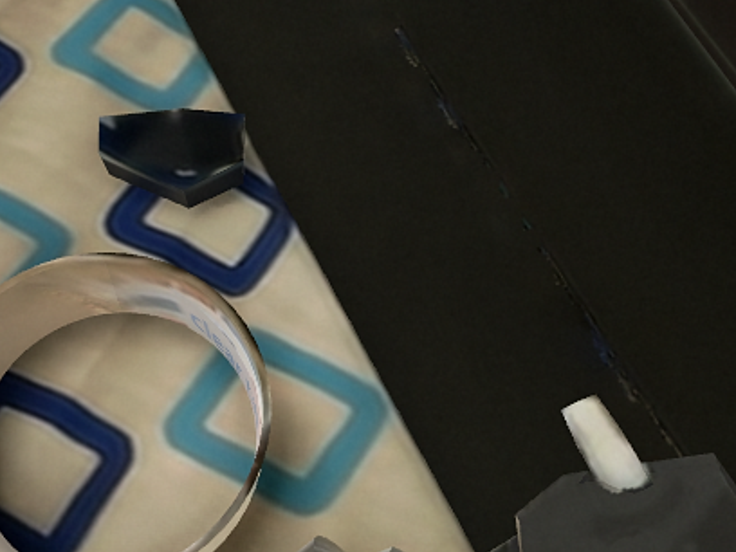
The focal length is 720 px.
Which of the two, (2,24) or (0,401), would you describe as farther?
(2,24)

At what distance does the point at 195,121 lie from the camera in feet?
0.73

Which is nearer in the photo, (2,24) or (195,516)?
(195,516)

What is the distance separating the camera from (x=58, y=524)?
17.8 centimetres

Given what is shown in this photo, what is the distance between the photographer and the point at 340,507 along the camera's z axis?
0.637ft

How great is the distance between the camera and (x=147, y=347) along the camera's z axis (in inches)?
8.00

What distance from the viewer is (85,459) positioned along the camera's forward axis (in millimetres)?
186

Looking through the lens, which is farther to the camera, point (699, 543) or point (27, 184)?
point (27, 184)

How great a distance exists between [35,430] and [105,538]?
0.04 metres

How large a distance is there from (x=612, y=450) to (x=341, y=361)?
9.2 centimetres

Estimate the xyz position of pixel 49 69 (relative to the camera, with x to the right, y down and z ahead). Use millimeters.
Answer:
(-107, -69, 237)

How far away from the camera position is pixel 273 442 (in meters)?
0.20

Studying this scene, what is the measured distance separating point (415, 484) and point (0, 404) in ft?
0.39

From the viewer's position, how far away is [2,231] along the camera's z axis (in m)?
0.21

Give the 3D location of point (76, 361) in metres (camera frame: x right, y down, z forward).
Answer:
(-0.084, 0.024, 0.197)

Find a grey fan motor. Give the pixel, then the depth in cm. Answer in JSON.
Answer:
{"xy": [662, 547], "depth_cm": 12.9}

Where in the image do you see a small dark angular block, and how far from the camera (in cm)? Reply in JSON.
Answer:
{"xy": [174, 145], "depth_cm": 21.8}

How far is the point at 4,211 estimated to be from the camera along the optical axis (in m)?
0.21

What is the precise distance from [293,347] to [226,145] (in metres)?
0.07
